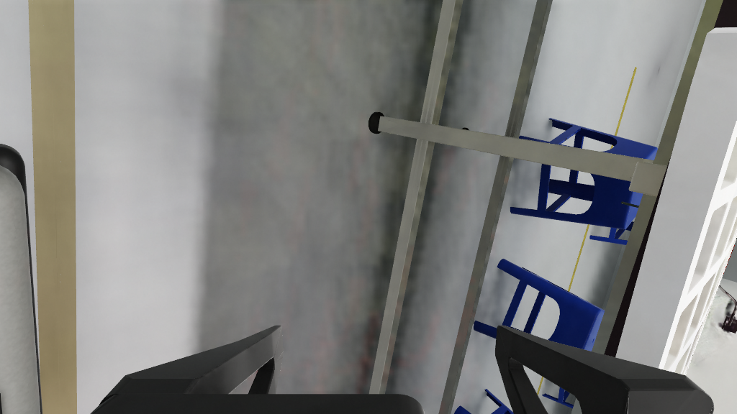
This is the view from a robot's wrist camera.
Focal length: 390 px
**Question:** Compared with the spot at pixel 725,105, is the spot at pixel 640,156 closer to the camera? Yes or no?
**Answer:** no

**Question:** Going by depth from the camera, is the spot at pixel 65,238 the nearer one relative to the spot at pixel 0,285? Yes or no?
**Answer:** no

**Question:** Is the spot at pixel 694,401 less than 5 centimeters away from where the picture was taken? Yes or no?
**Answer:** no

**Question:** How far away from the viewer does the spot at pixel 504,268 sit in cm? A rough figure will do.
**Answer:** 190

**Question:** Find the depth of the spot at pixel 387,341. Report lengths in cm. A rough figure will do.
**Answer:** 107

